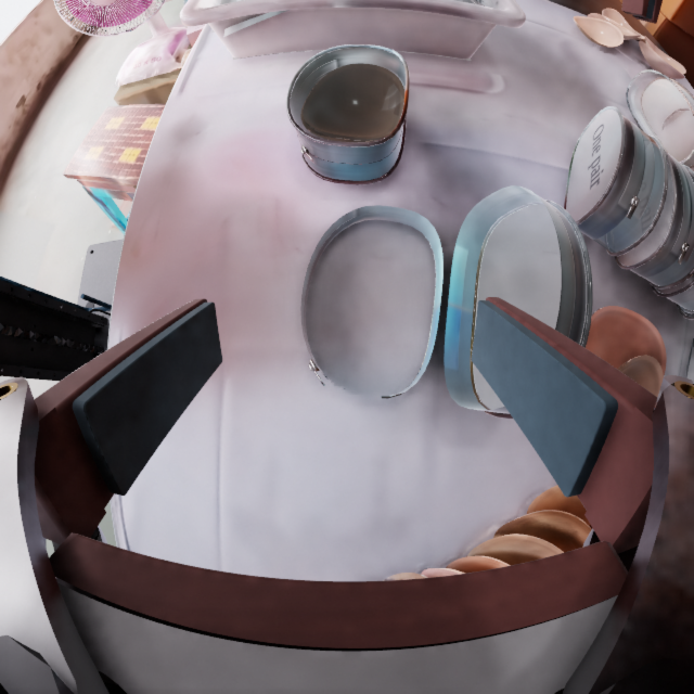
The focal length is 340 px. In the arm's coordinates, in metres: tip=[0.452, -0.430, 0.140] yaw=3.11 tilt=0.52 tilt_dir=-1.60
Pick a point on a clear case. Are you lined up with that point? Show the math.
Clear case: at (625, 176)
Where the gripper would land: (349, 363)
Error right in the picture ≈ 0.237 m
Error up in the picture ≈ 0.148 m
Picture right, in the arm's axes = (cos(yaw), sin(yaw)) = (cos(3.11), sin(3.11)) = (-1.000, 0.032)
Picture up, in the arm's axes = (-sin(yaw), cos(yaw)) = (-0.032, -1.000)
Move = error right * picture right + error up * picture up = 0.237 * (-1.000, 0.032) + 0.148 * (-0.032, -1.000) = (-0.242, -0.140) m
New position = tip + move = (0.452, -0.430) + (-0.242, -0.140) = (0.210, -0.570) m
Distance to move = sqrt((-0.242)^2 + (-0.140)^2) = 0.280 m
Lined up (within 0.02 m)? 0.280 >= 0.02, so no
